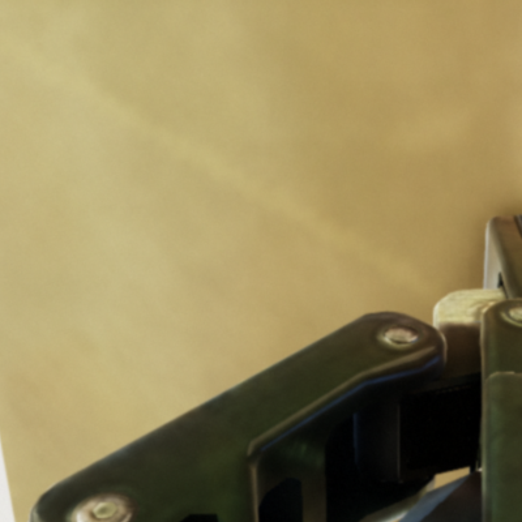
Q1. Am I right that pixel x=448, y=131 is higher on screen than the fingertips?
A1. Yes.

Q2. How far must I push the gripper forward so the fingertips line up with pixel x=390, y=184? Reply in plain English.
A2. About 1.1 cm.

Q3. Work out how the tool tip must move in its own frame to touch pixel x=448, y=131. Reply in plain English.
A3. 1.3 cm left, 2.3 cm up and 0.8 cm forward, relative to the hand.

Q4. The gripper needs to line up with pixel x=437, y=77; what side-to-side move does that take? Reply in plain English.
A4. Estimate: 1.5 cm left.

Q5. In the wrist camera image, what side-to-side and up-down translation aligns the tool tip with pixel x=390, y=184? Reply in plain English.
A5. 2.3 cm left and 1.2 cm up, then it's aligned.

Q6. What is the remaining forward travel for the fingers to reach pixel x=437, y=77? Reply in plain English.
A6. 0.9 cm forward.

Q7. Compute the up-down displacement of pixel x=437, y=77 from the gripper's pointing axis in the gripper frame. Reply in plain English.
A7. Around 3.3 cm up, I think.

